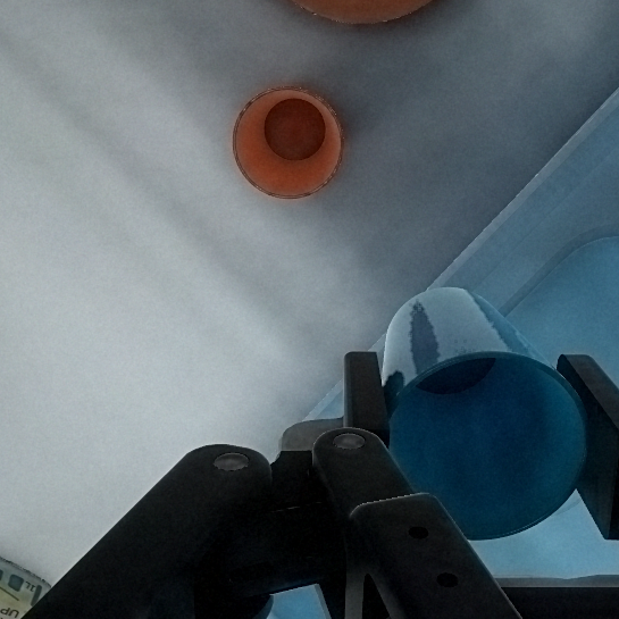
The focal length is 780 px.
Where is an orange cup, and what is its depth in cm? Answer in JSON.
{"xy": [290, 119], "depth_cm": 33.4}
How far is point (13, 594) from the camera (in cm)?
39.2
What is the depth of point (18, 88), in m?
0.333
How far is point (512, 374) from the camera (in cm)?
18.7
